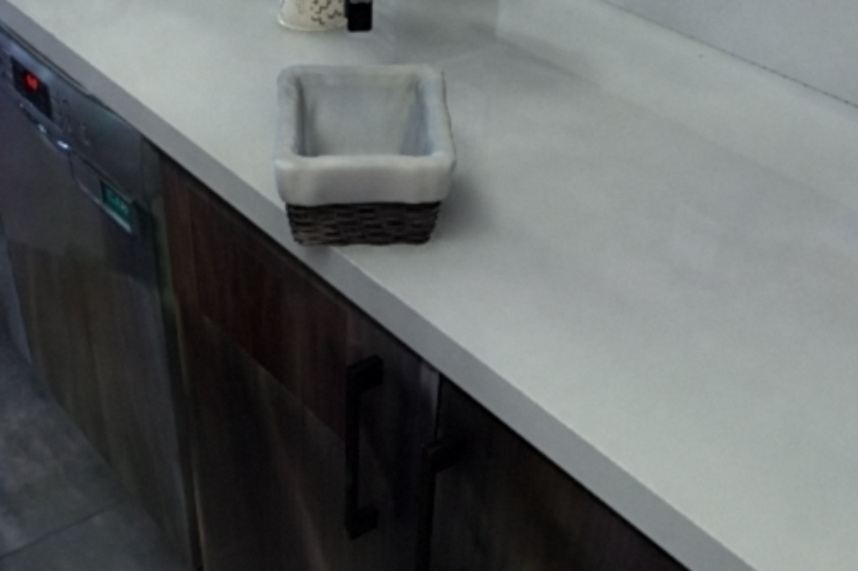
Query: Edge to edge, how wide is the basket near <334, 176>? Give it in centimeters.
Result: About 15.0 centimeters across.
Query: What's the camera depth reading for the basket near <334, 176>? Give it in centimeters.
Result: About 93.4 centimeters from the camera.
